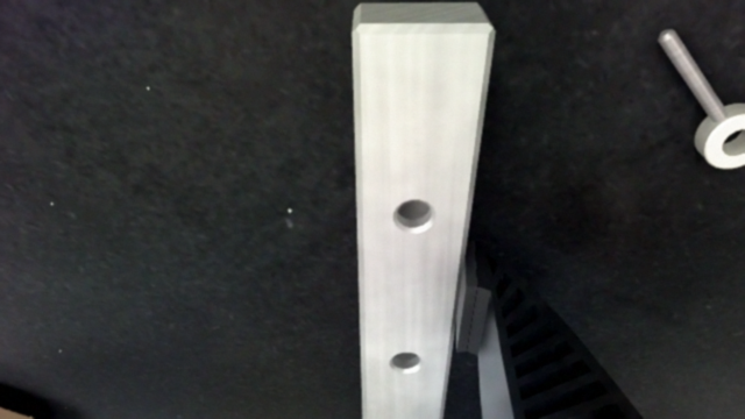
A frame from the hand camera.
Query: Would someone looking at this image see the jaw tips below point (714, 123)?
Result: Yes
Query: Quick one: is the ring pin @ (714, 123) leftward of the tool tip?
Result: No
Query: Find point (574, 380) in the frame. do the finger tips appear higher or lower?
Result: Higher
